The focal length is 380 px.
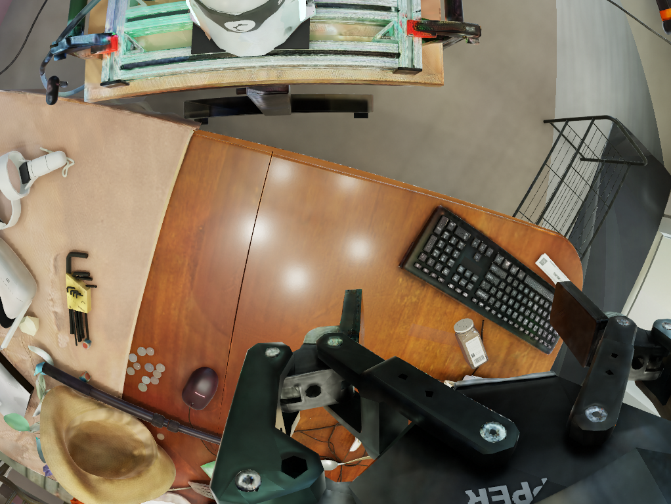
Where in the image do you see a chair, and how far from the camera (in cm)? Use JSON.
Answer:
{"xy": [50, 482], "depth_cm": 115.3}

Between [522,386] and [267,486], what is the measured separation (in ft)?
0.23

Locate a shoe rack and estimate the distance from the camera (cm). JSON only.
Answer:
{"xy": [644, 163], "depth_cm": 109.7}

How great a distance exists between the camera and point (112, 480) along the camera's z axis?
1.774 ft

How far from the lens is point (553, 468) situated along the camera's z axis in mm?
60

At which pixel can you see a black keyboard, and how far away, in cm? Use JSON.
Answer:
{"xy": [530, 297], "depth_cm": 73.5}

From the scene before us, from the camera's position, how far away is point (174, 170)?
2.000ft

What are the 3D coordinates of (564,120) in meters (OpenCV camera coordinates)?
(0.953, -0.544, 1.296)

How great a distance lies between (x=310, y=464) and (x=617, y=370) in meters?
0.08

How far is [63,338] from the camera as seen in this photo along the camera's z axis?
2.166ft

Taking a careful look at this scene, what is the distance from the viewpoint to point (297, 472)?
0.240 feet

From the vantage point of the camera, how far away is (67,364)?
2.217 ft

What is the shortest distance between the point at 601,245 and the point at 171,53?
2030 mm

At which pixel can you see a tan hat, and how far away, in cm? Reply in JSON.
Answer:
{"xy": [86, 458], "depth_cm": 61.6}

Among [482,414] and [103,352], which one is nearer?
[482,414]

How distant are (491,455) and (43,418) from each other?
0.79m

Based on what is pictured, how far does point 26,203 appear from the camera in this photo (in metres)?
0.58

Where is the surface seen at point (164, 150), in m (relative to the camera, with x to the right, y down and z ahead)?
(-0.302, -0.176, 0.599)

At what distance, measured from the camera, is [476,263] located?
27.50 inches

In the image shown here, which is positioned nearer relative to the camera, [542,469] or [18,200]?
[542,469]

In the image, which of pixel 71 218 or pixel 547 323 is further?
pixel 547 323
